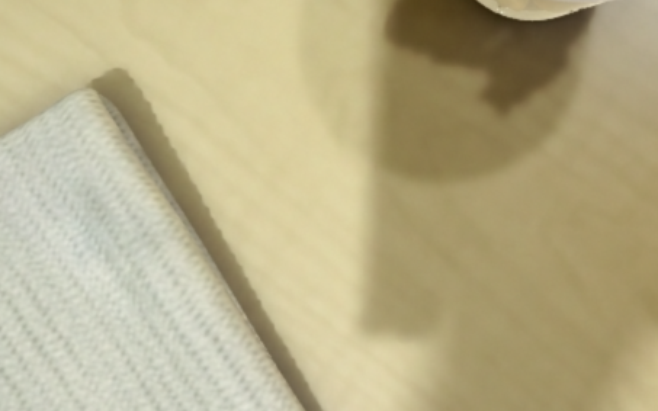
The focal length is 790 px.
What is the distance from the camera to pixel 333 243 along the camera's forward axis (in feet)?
0.820

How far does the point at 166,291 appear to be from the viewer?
0.230 m

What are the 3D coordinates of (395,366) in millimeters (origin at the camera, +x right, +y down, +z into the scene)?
(21, 51, 245)

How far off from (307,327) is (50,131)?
94 mm

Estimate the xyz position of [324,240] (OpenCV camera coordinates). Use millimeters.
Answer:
(-1, 11, 250)

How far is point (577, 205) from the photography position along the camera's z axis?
0.245 m

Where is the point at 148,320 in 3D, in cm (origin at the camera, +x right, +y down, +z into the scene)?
(-5.2, 3.4, 23.5)

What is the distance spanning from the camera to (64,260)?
24.2cm

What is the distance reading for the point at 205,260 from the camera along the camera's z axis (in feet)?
0.784

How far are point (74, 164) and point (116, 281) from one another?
3.5 centimetres

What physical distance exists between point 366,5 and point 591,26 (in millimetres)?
73

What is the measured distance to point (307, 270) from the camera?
0.820 feet

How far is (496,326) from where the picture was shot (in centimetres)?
24.4

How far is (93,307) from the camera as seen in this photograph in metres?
0.242

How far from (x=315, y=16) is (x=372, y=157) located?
0.159 feet

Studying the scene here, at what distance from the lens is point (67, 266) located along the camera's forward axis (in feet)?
0.793
